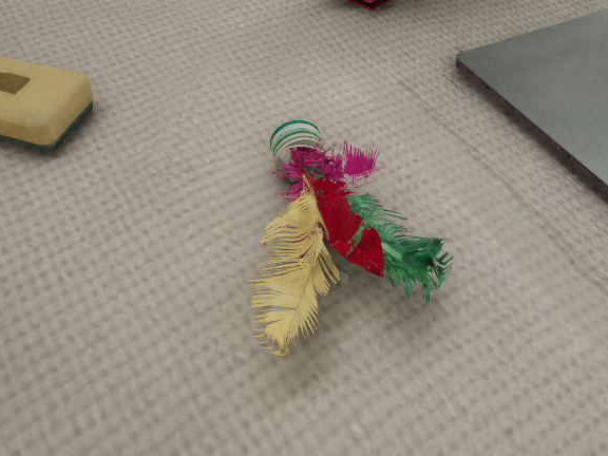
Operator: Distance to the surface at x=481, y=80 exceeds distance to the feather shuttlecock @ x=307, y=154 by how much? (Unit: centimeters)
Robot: by 10.2 centimeters
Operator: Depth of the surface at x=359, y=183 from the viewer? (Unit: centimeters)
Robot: 49.3 centimeters, roughly.
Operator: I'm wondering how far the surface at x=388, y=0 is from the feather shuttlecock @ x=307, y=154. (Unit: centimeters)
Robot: About 29.1 centimeters.
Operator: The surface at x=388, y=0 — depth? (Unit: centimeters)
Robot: Its depth is about 67.0 centimeters.
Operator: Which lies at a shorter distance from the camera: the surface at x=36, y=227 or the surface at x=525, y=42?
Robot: It's the surface at x=36, y=227.
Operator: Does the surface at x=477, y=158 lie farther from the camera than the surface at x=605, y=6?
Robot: no
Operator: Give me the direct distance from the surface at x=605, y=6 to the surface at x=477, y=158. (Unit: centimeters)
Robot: About 29.6 centimeters, straight-line.
